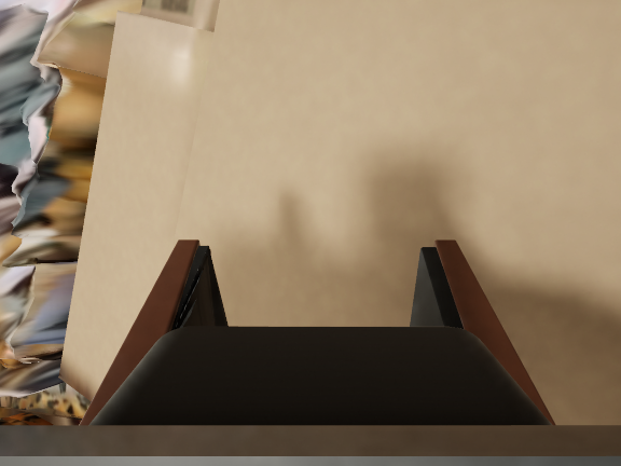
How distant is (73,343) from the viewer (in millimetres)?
286

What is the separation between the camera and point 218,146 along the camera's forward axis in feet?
0.650

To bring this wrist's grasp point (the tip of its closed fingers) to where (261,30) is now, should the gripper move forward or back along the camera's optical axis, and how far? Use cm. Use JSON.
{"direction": "forward", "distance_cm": 7.0}

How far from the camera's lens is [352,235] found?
6.55 inches

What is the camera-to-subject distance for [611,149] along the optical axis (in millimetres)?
121

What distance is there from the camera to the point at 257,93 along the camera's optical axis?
0.603 ft

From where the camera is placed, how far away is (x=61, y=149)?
27.0 centimetres

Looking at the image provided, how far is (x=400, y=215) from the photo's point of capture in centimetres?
15.5

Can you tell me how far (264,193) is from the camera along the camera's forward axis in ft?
0.613

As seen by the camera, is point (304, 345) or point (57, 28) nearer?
point (304, 345)

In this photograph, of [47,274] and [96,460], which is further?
[47,274]

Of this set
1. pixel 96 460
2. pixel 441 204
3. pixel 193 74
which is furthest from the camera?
pixel 193 74

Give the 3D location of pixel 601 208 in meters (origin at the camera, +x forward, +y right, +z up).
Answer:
(0.124, 0.071, 0.006)

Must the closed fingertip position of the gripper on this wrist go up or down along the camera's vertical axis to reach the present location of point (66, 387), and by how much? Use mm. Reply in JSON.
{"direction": "down", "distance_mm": 117}

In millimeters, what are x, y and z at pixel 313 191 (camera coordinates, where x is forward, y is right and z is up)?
(174, 1, 14)

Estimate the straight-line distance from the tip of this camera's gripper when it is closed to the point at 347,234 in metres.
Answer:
0.060

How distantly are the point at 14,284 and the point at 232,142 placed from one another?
182 millimetres

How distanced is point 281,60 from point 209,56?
0.119ft

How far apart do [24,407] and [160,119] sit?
38.3cm

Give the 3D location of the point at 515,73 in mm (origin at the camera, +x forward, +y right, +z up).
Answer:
(132, 54, 41)

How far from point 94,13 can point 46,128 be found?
0.210 feet

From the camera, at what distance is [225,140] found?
19.5 cm

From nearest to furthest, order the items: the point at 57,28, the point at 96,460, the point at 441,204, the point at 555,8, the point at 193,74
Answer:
the point at 96,460
the point at 555,8
the point at 441,204
the point at 193,74
the point at 57,28

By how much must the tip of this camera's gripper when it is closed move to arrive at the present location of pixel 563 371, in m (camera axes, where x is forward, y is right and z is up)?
(0.022, 0.065, -0.023)

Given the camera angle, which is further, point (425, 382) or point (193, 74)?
point (193, 74)

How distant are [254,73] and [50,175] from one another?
0.147 m

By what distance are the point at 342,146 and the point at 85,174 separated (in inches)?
7.10
